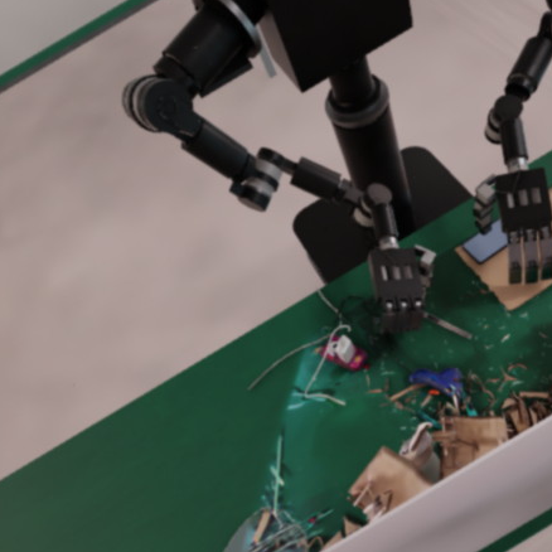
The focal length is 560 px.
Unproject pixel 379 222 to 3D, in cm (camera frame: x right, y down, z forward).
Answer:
(23.8, -12.1, 127.1)

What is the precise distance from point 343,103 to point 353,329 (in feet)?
1.814

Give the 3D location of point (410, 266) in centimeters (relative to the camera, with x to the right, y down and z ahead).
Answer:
(29.5, -2.0, 121.4)

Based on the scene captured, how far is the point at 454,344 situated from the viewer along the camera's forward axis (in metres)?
1.240

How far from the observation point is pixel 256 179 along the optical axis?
4.354ft

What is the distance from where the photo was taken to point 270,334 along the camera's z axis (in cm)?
142.5

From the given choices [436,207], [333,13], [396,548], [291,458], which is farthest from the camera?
[436,207]

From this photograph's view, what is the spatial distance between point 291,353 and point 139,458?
17.67 inches

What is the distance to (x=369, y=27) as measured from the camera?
3.952 feet

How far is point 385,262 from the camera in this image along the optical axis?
47.99 inches

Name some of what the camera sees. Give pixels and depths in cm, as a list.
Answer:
- blue glue gun (454, 385): 115.6 cm

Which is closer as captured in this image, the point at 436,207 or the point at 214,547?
the point at 214,547

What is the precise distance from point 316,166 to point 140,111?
1.444 ft

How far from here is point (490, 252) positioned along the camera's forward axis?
1317 mm

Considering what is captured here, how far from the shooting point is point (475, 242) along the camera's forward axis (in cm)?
134.7

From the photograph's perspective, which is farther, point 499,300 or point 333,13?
point 499,300

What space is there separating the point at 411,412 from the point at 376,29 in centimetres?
82.8

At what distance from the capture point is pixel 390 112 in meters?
1.434
